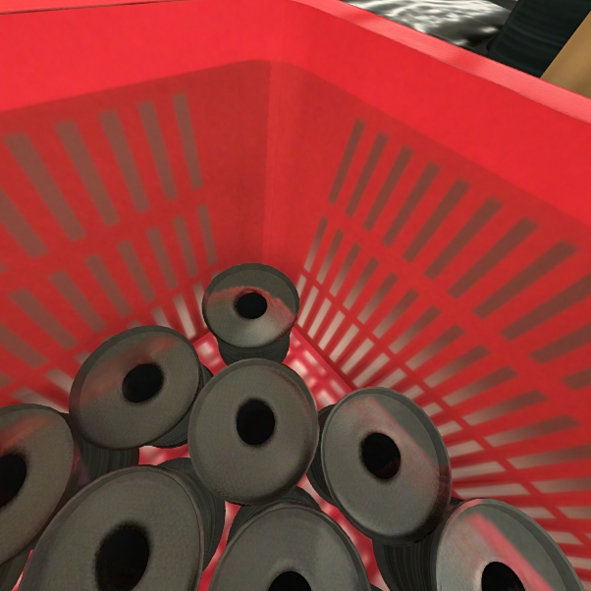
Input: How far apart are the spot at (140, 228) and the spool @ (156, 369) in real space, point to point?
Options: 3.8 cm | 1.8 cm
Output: 3.8 cm
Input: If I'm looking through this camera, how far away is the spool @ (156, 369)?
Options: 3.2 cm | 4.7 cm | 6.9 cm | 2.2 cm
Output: 6.9 cm
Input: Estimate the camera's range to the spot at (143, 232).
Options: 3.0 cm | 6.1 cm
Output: 6.1 cm
